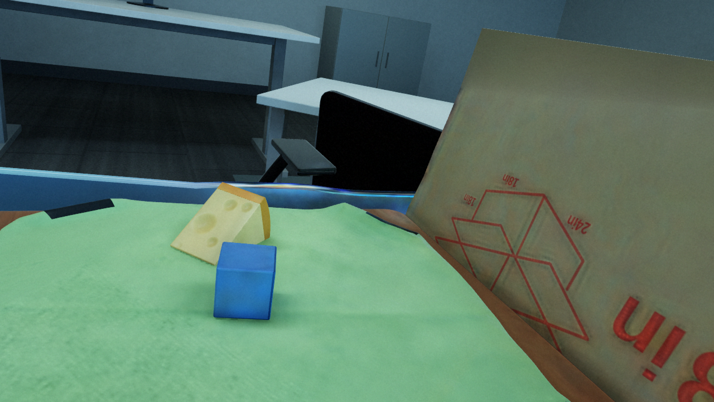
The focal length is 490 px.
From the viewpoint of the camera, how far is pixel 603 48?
28.5cm

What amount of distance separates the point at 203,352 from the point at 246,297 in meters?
0.03

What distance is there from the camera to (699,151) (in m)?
0.23

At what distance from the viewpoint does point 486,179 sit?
35.7cm

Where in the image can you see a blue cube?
(256, 284)

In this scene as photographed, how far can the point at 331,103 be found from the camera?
3.563ft

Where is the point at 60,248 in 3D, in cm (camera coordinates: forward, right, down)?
(28.6, -17.3, 2.7)

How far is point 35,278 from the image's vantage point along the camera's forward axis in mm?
255

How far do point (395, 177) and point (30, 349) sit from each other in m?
0.93

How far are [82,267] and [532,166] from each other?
276 millimetres

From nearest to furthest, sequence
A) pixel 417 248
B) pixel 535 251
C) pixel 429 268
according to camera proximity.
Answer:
pixel 535 251, pixel 429 268, pixel 417 248

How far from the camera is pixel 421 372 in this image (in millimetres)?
234

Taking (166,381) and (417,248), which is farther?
(417,248)

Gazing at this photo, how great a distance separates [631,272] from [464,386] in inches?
4.09

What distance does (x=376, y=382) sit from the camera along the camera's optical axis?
0.22m

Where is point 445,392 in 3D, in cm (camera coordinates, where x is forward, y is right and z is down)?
(22.4, 4.1, 8.7)

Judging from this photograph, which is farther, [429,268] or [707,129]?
[429,268]

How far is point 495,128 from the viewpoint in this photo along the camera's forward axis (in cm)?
35.6
